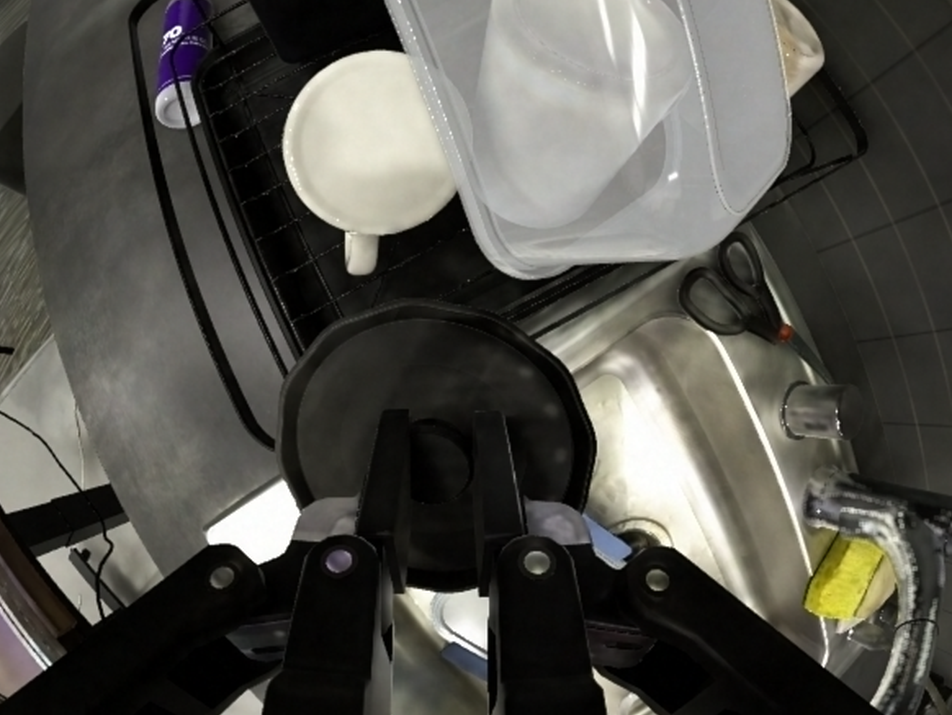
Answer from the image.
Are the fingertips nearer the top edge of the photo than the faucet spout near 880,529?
Yes.
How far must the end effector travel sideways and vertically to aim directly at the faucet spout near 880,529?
It needs 0.306m right and 0.128m down.
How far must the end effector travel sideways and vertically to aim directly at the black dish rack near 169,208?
It needs 0.119m left and 0.049m up.
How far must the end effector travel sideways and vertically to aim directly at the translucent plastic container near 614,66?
It needs 0.046m right and 0.091m up.
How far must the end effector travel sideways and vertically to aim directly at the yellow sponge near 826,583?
It needs 0.337m right and 0.230m down.
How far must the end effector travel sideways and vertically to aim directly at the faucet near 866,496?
It needs 0.315m right and 0.127m down.
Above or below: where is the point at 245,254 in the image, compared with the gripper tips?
The point at 245,254 appears above the gripper tips in the image.
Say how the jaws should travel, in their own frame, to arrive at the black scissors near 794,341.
Move 0.279m right, 0.056m down and 0.165m forward.
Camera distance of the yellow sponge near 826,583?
It's roughly 0.246m from the lens.
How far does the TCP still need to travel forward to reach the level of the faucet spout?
0.018m in the pointing direction.
